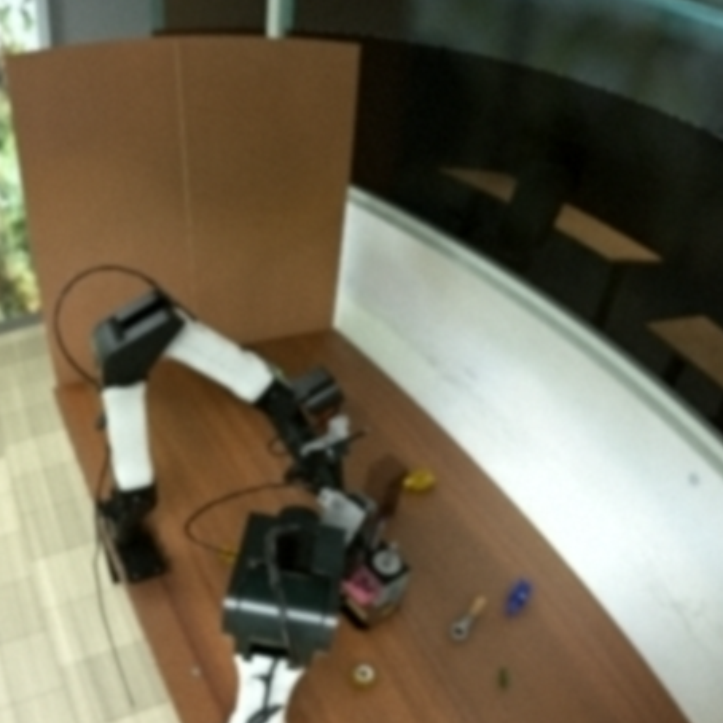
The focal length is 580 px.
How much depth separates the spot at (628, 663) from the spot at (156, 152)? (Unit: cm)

About 25.8 centimetres.

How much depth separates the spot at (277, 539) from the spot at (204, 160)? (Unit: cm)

About 72.9 centimetres.

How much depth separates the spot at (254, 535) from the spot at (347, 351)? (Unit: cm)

About 112.8 centimetres.

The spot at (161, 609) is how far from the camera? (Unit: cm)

82.4 centimetres from the camera.

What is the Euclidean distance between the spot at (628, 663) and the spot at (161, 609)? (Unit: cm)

Estimated: 86.1 centimetres.

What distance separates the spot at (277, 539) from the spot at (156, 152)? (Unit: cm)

97.6 centimetres

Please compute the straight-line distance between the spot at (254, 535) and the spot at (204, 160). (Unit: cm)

Looks like 101.5 centimetres.

